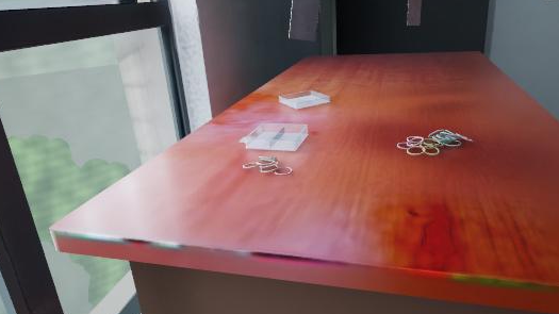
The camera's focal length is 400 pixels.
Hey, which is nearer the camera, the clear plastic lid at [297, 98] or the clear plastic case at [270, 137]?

The clear plastic case.

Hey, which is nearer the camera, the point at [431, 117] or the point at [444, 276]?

The point at [444, 276].

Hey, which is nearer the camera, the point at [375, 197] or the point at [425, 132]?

The point at [375, 197].

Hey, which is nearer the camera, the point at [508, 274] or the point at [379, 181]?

The point at [508, 274].

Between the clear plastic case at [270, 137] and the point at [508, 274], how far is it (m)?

0.329 meters.

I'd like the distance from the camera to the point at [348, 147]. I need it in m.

0.489 meters.

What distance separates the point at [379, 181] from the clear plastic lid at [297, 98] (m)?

0.367 meters.

